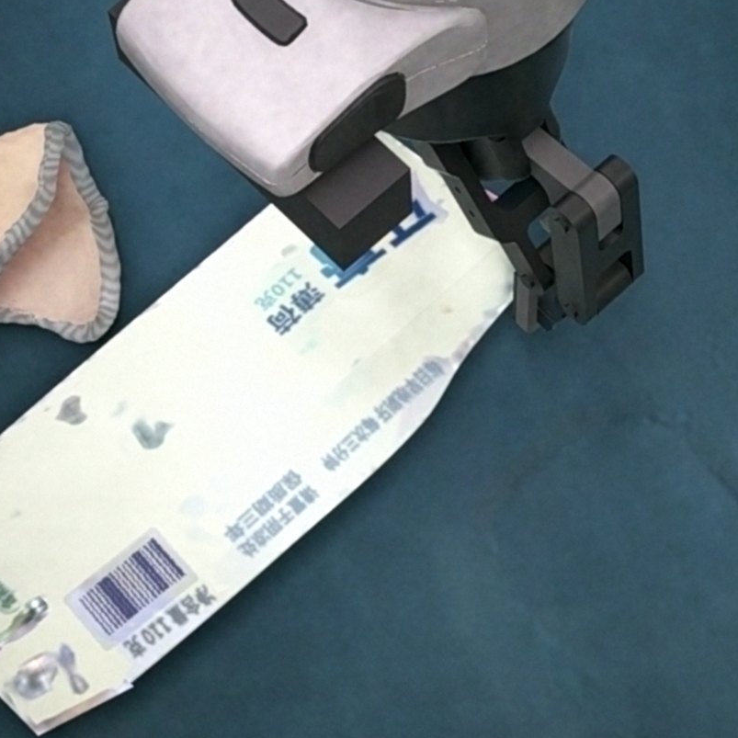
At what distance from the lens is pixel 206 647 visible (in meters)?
0.844

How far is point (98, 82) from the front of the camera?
0.919m

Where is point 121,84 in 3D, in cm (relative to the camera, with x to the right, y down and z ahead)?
(-8.3, -9.6, 91.9)

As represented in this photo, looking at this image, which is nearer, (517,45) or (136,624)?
(517,45)

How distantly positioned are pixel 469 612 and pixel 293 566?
0.186 feet

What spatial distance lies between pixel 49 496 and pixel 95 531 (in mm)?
20

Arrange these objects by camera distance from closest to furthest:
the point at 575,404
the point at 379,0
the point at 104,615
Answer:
the point at 379,0 → the point at 104,615 → the point at 575,404

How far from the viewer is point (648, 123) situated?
91.1 centimetres

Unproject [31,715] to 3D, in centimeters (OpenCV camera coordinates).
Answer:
(-10.0, 10.3, 81.0)

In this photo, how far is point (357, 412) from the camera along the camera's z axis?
33.16 inches

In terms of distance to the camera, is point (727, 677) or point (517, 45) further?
point (727, 677)

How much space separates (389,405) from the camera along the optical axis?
2.772ft

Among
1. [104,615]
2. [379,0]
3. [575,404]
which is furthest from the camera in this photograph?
[575,404]

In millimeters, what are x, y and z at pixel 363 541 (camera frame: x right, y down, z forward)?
(-2, 54, 856)

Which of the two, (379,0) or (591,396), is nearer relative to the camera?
(379,0)

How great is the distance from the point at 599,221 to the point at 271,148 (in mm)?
124

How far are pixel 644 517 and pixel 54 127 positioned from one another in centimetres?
22.7

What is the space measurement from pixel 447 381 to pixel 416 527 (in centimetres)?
4.7

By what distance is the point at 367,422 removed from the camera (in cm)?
84.3

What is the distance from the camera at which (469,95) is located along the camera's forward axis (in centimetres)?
72.7

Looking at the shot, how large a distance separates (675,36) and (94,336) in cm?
22.3

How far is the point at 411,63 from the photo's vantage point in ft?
2.225

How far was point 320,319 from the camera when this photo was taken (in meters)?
0.852
